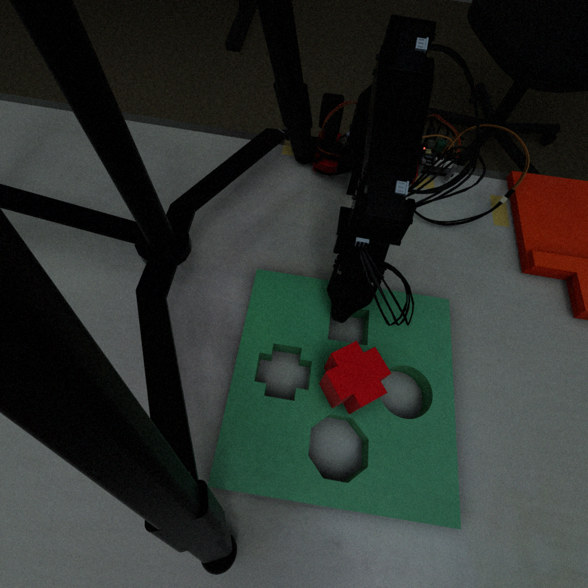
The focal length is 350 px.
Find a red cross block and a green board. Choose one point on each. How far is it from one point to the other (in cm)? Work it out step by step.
Red cross block: pixel (364, 371), depth ~ 23.2 cm
Green board: pixel (254, 451), depth ~ 24.7 cm
Gap in the image plane ~ 9.6 cm
Depth gap = 24.7 - 23.2 = 1.5 cm
Total distance = sqrt(gap in the image plane**2 + depth gap**2) = sqrt(9.6**2 + 1.5**2) = 9.7 cm
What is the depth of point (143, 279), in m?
0.250
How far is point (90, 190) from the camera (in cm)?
36.7
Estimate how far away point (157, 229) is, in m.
0.236
